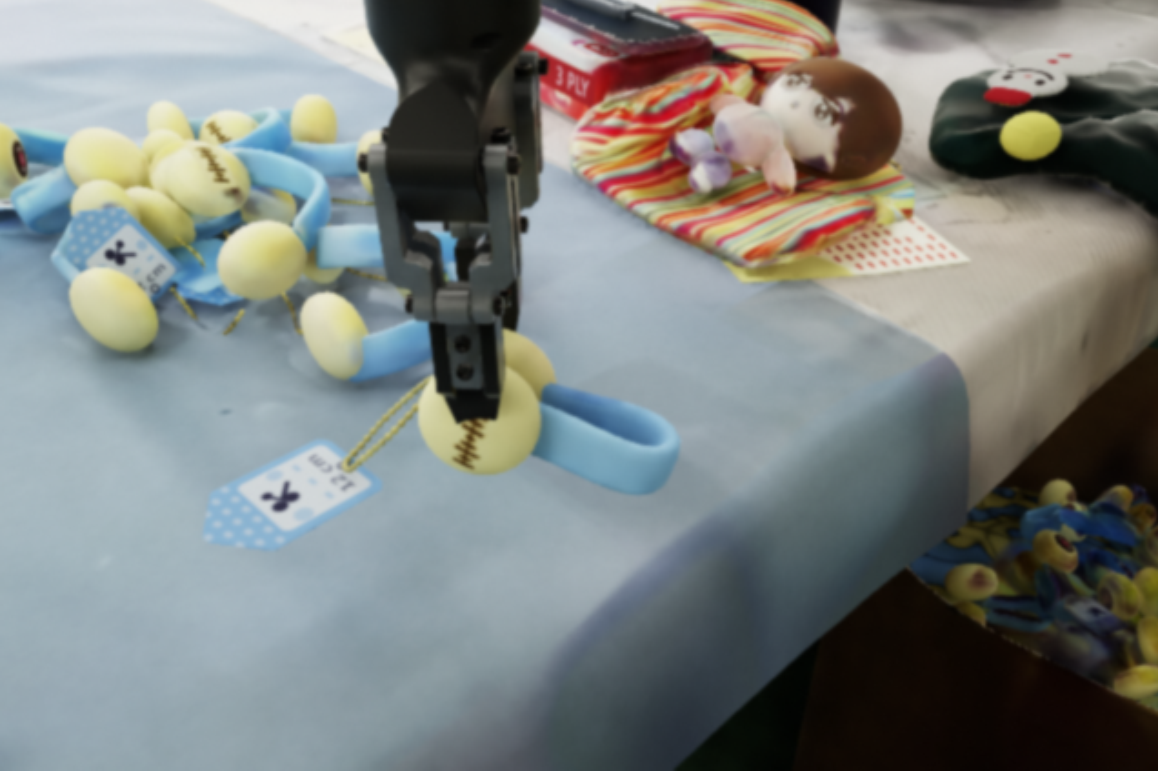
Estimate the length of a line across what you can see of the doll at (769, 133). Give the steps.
Actual size ~ 15.6 cm
Edge pixels: (674, 157), (897, 102)
Size in pixels = sqrt((897 - 674)**2 + (157 - 102)**2) = 230 px
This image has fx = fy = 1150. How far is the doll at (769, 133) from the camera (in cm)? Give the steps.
Depth = focal length * actual size / size in pixels = 1150 * 15.6 / 230 = 78.0 cm
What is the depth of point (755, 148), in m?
0.733
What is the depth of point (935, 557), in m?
1.052
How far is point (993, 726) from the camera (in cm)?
88.3
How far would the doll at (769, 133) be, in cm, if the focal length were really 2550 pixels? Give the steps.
Depth = focal length * actual size / size in pixels = 2550 * 15.6 / 230 = 173.0 cm
